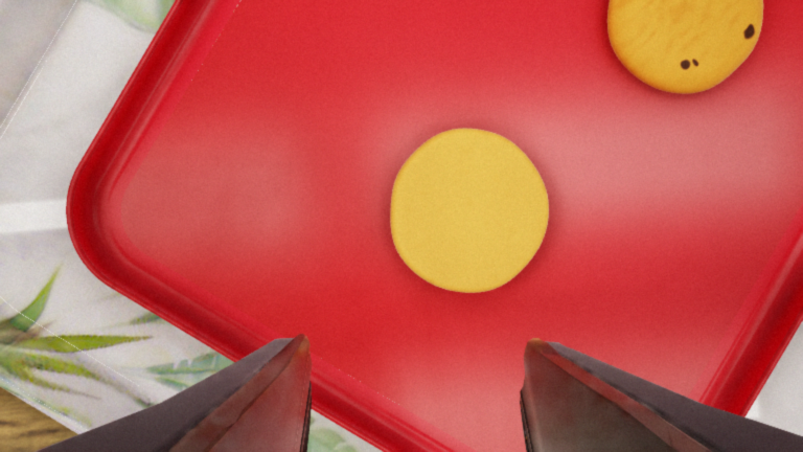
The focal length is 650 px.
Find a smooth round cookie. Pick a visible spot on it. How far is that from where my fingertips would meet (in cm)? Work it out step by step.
Where the fingertips would meet: at (419, 322), depth ≈ 9.3 cm
Smooth round cookie: at (456, 195), depth ≈ 17.2 cm
Ahead = object depth - fingertip depth = 17.2 - 9.3 = 7.9 cm
Right of the fingertips ≈ 1.2 cm
Down from the fingertips ≈ -2.2 cm
Total distance = √(ahead² + right² + down²) = √(7.9² + 1.2² + (-2.2)²) = 8.3 cm
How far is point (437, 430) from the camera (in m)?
0.183
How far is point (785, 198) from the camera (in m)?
0.185
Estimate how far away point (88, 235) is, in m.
0.179
